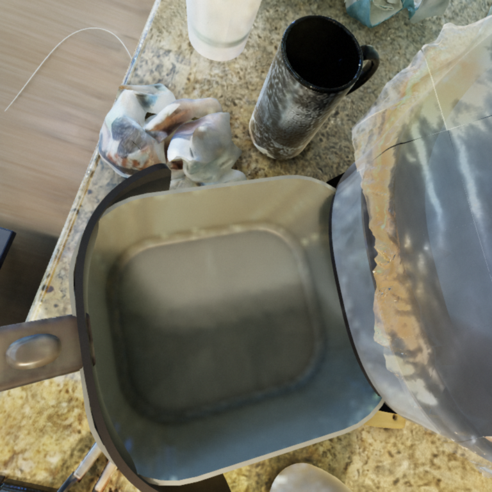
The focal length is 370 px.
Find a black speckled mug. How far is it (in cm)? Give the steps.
Pixel: (316, 62)
Opposite edges: (250, 136), (349, 30)
Apparent size = sqrt((349 - 250)**2 + (136 - 30)**2) = 145 px
Physical size ~ 16.6 cm
Depth = focal length * physical size / apparent size = 370 * 16.6 / 145 = 42.4 cm
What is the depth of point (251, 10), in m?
0.324
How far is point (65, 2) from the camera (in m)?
1.415
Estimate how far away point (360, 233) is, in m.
0.237
